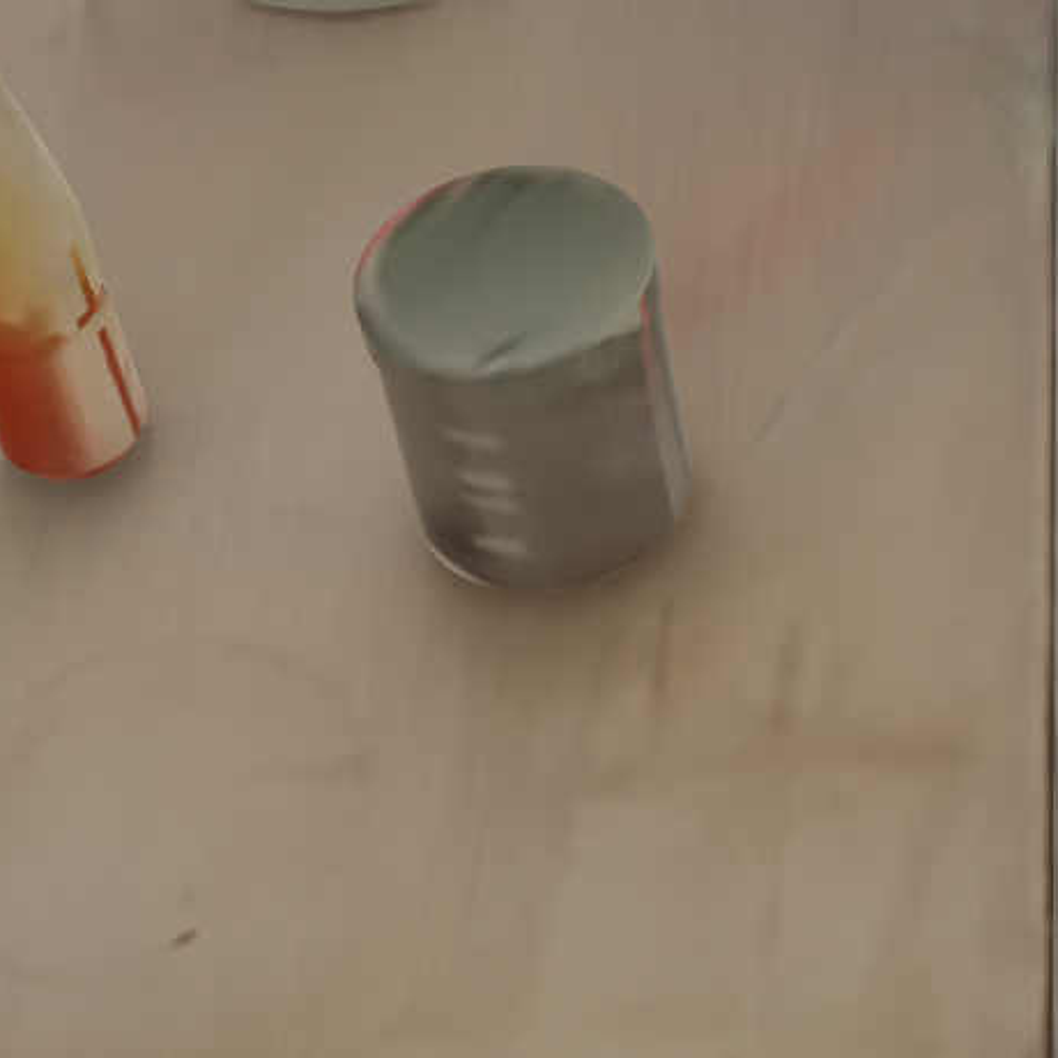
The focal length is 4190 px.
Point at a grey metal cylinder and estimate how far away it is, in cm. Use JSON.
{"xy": [465, 330], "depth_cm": 137.2}
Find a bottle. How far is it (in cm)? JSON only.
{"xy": [17, 270], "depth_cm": 143.6}
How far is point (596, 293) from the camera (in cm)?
137.2
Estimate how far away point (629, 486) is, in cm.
140.9
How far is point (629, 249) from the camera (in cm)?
138.4
